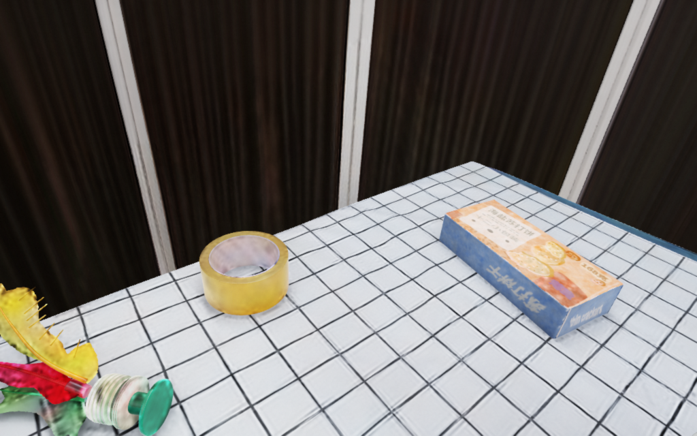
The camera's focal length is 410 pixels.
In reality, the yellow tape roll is 9.2 cm wide.
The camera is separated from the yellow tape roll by 48.8 cm.
